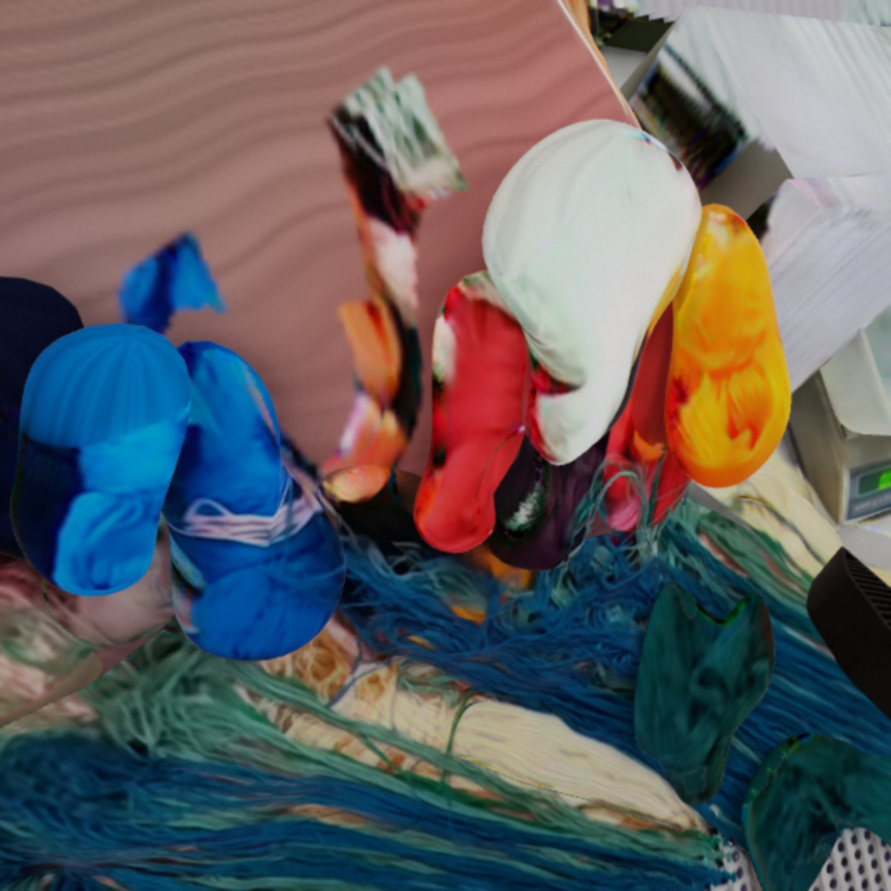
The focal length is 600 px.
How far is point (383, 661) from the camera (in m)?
0.400
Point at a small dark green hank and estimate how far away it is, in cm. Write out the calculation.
Position in the image: (702, 668)
Opposite edges: (683, 802), (714, 616)
Span in pixels = sqrt((714 - 683)^2 + (802 - 616)^2) = 189 px
Real span: about 15.6 cm
Depth = focal length * real span / span in pixels = 600 * 15.6 / 189 = 49.5 cm
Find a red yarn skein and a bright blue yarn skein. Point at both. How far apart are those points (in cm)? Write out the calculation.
Red yarn skein: at (485, 419), depth: about 29.1 cm
Bright blue yarn skein: at (96, 472), depth: about 23.0 cm
Difference in the image plane: about 15.4 cm
Depth difference = 29.1 - 23.0 = 6.1 cm
Straight-line distance = sqrt(difference in the image plane^2 + depth difference^2) = sqrt(15.4^2 + 6.1^2) = 16.6 cm
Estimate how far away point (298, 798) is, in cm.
40.1
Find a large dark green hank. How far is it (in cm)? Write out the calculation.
Position in the image: (783, 822)
Opposite edges: (815, 734), (815, 878)
Span in pixels = 878 - 734 = 144 px
Real span: about 11.8 cm
Depth = focal length * real span / span in pixels = 600 * 11.8 / 144 = 49.2 cm
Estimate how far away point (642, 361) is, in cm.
34.9
